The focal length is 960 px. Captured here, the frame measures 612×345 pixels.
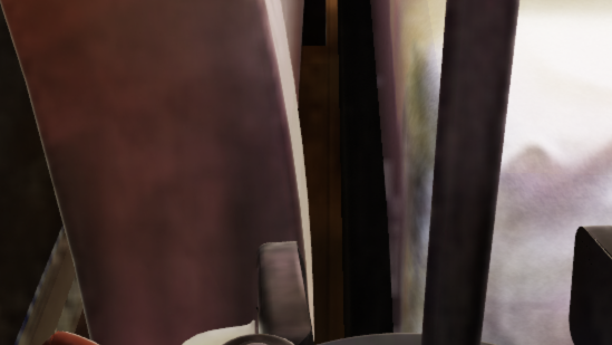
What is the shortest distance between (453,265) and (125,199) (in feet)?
0.795

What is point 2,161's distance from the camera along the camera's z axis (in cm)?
106.0

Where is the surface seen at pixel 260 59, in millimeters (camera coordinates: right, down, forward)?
(-16, -40, 341)

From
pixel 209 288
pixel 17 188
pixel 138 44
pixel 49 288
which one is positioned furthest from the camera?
pixel 49 288

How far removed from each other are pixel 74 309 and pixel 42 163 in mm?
208

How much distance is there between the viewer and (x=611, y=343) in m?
0.153

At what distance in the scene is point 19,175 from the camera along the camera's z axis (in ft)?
3.674

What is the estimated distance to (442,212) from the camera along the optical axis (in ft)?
0.480

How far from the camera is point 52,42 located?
1.113 feet

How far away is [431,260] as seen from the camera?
153 millimetres

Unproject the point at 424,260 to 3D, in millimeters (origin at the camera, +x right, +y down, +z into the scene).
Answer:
(58, 43, 476)

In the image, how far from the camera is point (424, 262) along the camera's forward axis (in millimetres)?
477

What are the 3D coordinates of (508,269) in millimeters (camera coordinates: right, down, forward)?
(93, 44, 446)

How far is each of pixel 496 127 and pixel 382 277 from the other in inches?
24.11

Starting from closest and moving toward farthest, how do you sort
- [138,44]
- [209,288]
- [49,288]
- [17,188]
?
1. [138,44]
2. [209,288]
3. [17,188]
4. [49,288]

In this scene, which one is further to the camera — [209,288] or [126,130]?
[209,288]

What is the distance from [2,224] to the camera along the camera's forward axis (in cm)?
106.2

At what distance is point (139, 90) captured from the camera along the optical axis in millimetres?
349

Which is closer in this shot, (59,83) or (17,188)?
(59,83)

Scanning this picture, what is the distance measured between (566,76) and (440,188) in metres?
0.360

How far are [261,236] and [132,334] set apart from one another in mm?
77

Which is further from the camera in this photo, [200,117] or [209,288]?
[209,288]
